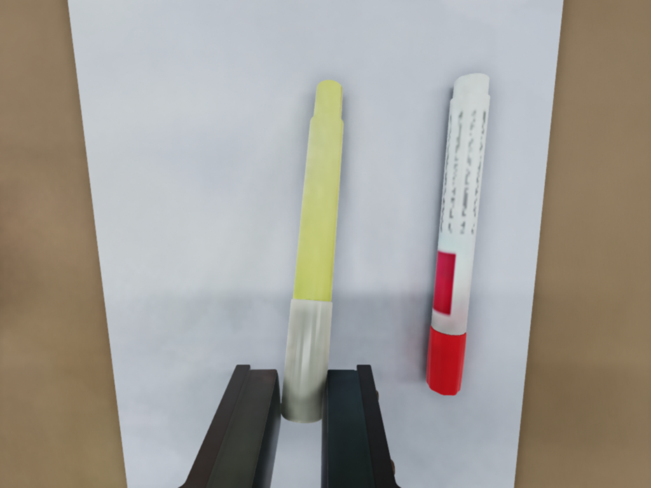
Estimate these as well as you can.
Prompt: does the red-capped white pen at column 465, row 93 sit closer to the lens than the surface at column 182, row 405 does
Response: Yes.

Prompt: What's the spatial distance between the yellow highlighter at column 311, row 265 and the red-capped white pen at column 465, row 93? Round it. Write numbers in words.
Response: Four inches.

Prompt: What depth does the camera see the surface at column 255, row 96 at? Round it. Write numbers in words.
Response: Five inches.

Prompt: What's the distance from my viewpoint to the surface at column 372, row 70? Round it. Write numbers in words.
Response: Five inches.

Prompt: What's the extra depth of the surface at column 161, row 115 beyond the yellow highlighter at column 311, row 265? Round it. Write numbers in words.
Response: One inch.

